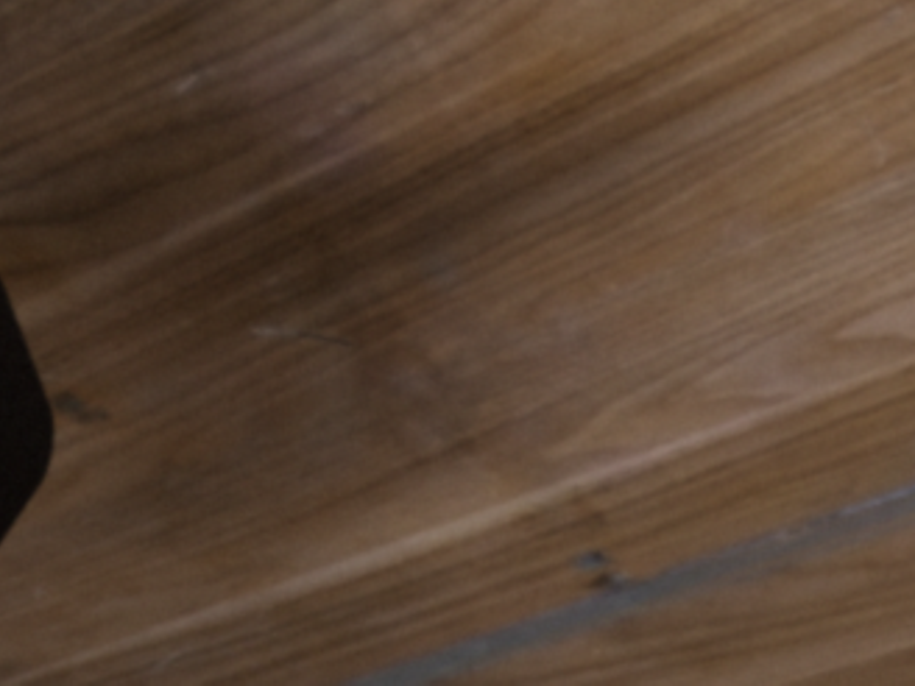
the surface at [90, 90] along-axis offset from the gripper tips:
21cm
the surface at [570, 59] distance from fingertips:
22cm
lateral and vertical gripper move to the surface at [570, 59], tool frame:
1cm right / 5cm down
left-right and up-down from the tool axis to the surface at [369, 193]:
7cm left / 10cm down
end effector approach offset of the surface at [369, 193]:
21cm
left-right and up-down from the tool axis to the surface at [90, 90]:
15cm left / 6cm down
